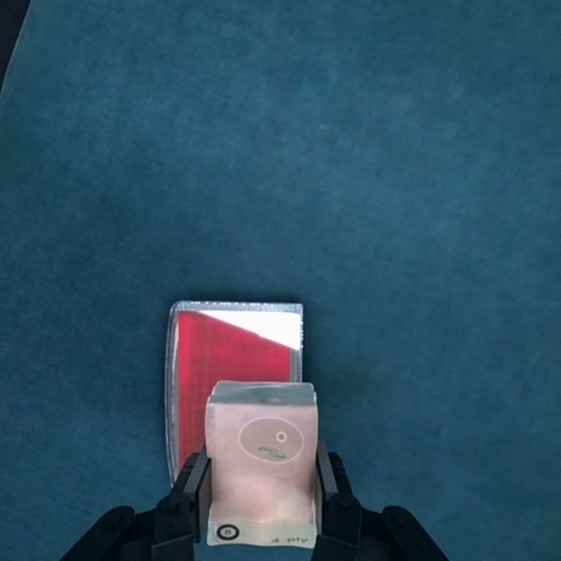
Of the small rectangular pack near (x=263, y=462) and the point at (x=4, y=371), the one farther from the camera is the point at (x=4, y=371).
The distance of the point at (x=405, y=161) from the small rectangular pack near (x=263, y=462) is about 184mm.
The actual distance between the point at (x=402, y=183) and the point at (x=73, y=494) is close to 302mm.
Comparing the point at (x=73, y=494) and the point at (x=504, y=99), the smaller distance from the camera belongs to the point at (x=504, y=99).
